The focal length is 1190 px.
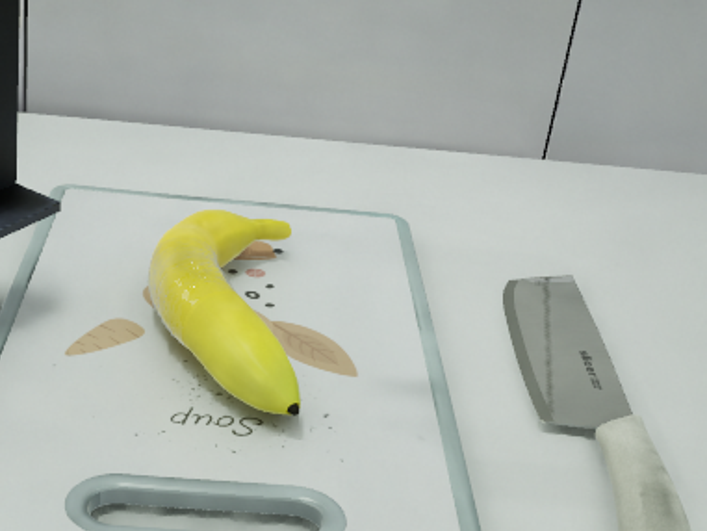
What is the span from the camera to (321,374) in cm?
57.7

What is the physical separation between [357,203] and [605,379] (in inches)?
9.75

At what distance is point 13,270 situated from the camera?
2.155 ft

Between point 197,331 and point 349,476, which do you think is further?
point 197,331

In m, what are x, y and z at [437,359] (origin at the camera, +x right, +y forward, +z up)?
(0.042, 0.606, -0.048)

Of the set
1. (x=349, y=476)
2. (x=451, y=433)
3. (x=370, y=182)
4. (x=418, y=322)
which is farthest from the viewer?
(x=370, y=182)

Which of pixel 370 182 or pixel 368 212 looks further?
pixel 370 182

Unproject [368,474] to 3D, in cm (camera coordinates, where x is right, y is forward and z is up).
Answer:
(0.6, 50.9, -9.0)

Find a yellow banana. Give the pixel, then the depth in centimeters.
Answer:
(188,286), 56.4 centimeters

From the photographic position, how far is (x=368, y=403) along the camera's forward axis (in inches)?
22.01

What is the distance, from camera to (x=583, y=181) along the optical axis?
897mm

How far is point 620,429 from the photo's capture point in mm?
565

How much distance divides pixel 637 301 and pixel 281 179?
0.256m

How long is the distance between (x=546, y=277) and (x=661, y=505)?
24.3cm

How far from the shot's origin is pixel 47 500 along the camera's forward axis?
1.521 ft

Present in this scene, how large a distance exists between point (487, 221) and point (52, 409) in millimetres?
372

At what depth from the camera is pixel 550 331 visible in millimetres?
664

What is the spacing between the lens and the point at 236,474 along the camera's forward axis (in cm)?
49.6
